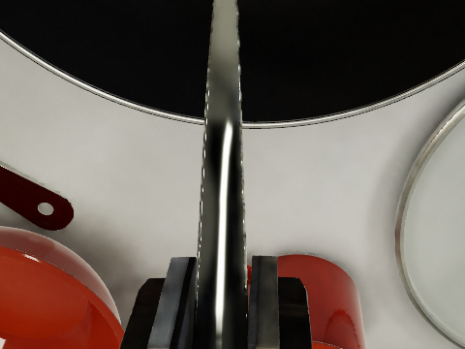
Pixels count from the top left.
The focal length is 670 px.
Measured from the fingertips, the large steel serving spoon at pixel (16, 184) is 0.25 metres away.
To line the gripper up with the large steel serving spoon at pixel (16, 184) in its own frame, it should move 0.14 metres to the left and 0.07 metres down.
